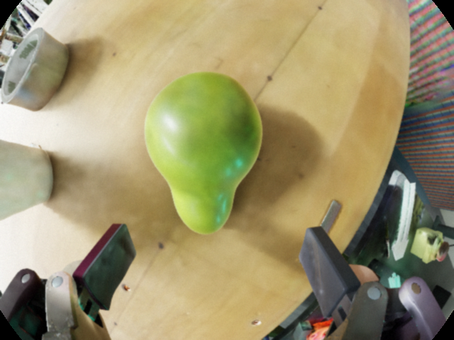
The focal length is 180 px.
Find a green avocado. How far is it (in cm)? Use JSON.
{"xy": [204, 159], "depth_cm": 7.3}
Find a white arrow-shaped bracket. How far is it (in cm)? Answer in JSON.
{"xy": [406, 217], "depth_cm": 22.8}
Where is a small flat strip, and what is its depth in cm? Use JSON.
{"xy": [335, 209], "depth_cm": 13.0}
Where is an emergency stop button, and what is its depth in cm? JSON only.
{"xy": [424, 234], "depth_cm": 20.3}
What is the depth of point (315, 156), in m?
0.132
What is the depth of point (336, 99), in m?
0.131
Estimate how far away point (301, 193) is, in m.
0.133
